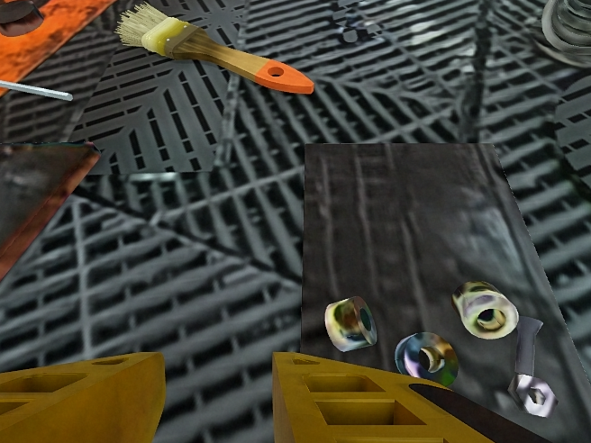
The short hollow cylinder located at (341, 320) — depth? Around 4.4 in.
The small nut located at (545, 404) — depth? Around 4.4 in.
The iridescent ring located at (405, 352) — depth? Around 4.4 in.
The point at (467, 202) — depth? Around 6.2 in.
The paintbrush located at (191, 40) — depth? Around 8.5 in.
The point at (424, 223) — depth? Around 5.9 in.
